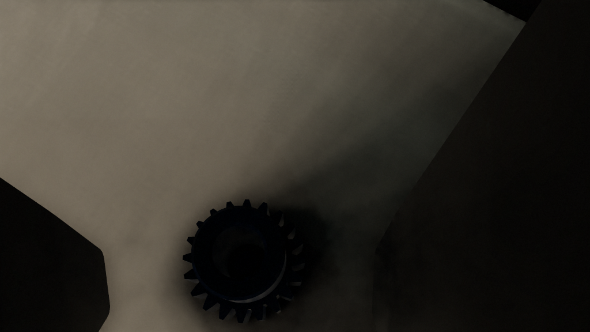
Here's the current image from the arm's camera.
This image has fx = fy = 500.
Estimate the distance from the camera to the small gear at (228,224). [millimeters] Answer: 83
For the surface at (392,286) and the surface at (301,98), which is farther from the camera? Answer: surface at (301,98)
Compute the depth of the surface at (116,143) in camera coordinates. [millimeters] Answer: 109
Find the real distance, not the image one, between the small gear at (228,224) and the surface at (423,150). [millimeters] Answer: 48
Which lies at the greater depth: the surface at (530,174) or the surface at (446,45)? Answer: surface at (446,45)
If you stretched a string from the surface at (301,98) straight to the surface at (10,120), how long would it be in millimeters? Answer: 64
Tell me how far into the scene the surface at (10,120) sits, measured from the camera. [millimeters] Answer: 110
